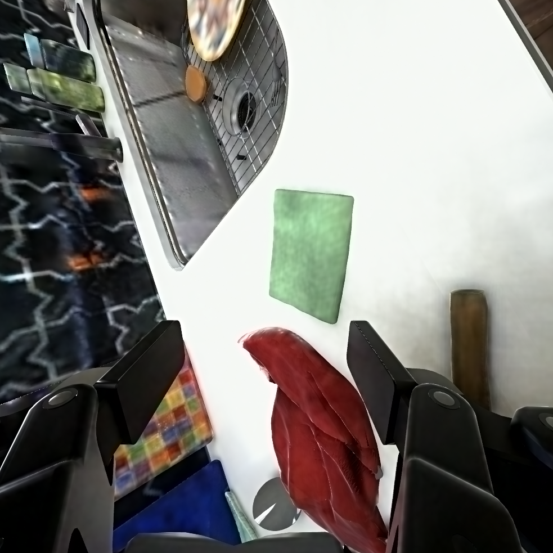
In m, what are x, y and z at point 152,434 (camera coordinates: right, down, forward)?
(-0.240, 0.307, 0.442)

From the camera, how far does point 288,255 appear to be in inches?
7.95

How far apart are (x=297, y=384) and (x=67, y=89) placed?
818mm

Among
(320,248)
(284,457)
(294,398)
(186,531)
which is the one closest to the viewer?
(320,248)

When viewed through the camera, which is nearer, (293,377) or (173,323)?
(173,323)

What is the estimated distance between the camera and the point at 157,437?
1.456ft

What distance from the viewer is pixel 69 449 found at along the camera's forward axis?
1.60 inches

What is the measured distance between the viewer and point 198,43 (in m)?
0.576

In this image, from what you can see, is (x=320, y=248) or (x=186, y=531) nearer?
(x=320, y=248)

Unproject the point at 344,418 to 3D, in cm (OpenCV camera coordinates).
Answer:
(5.5, 11.4, 18.1)

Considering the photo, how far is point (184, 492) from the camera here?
447 millimetres

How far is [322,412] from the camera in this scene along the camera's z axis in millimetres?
192

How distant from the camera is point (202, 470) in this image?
0.468m

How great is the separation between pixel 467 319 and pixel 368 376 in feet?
0.260

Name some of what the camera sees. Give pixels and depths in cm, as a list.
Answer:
- wooden spoon (476, 326): 11.2 cm
- fork (275, 69): 43.2 cm
- green sponge (307, 227): 18.0 cm
- dark red cloth (332, 409): 19.0 cm
- sink rack (240, 156): 58.6 cm

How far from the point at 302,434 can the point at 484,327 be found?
0.200 metres

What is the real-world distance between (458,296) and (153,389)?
14.4 centimetres

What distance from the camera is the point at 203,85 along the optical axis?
609 mm
